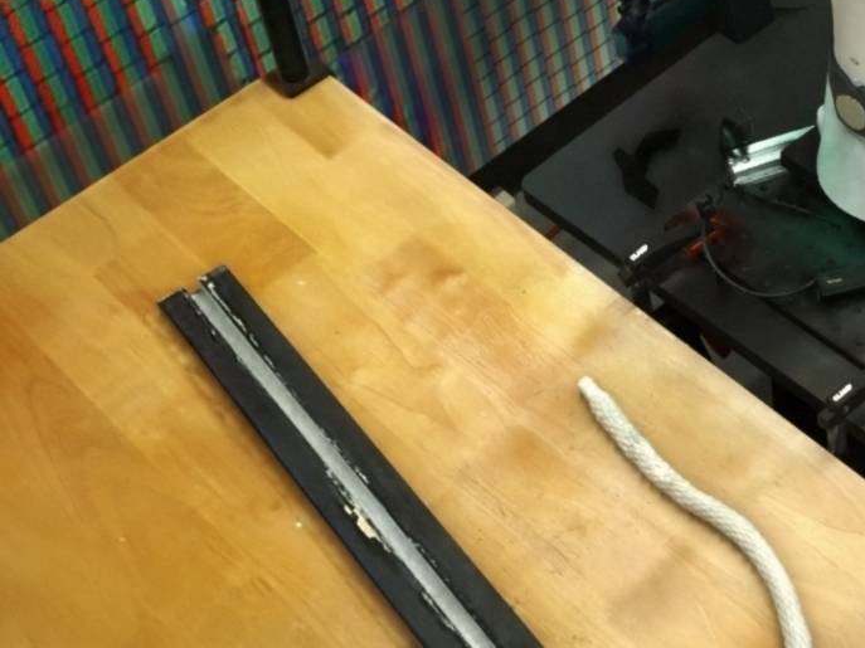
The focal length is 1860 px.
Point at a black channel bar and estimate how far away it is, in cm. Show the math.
Pixel: (262, 379)
Edge pixels: (310, 506), (378, 450)
Size in the image = √((378 - 310)² + (506 - 450)²) = 88 px
Real size ≈ 7.0 cm
Depth = focal length · real size / size in the image = 1860 · 7.0 / 88 = 148.0 cm
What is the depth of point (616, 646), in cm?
135.7
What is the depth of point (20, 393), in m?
1.56
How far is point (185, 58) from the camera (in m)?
2.07
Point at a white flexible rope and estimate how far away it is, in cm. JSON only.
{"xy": [732, 522], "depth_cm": 140.1}
